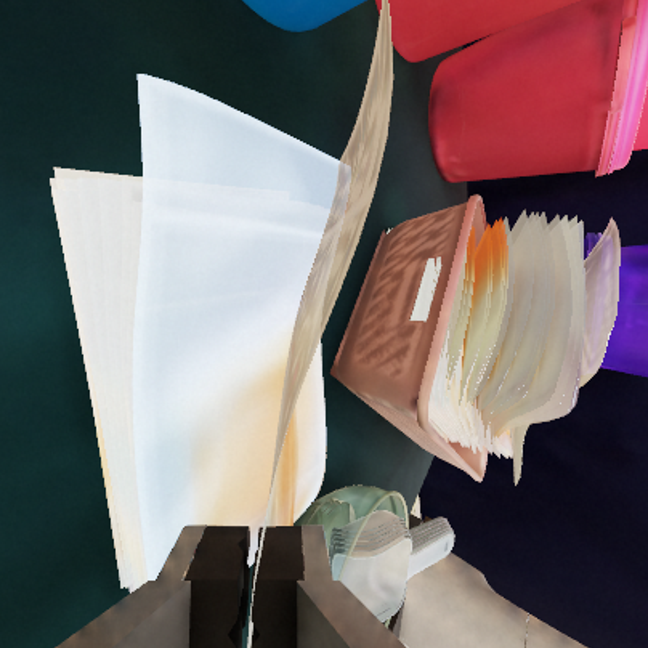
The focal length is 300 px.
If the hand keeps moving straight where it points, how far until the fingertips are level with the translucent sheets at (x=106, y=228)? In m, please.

Measured along the approach axis, the fingertips are short of the translucent sheets at (x=106, y=228) by 0.005 meters.

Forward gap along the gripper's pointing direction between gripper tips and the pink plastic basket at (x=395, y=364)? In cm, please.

Projected onto the approach axis, the distance from the fingertips to the pink plastic basket at (x=395, y=364) comes to 15.1 centimeters.

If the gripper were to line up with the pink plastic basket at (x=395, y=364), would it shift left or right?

Aligning the TCP with the pink plastic basket at (x=395, y=364) requires a shift to the right.

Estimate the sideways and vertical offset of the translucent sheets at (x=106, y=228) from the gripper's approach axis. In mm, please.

The alignment correction needed for the translucent sheets at (x=106, y=228) in the gripper frame is 42 millimeters left and 80 millimeters up.

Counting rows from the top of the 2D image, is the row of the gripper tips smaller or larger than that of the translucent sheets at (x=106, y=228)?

The row number is larger for the gripper tips.

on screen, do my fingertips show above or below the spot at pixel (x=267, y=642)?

The fingertips appear above the spot at pixel (x=267, y=642) in the photo.

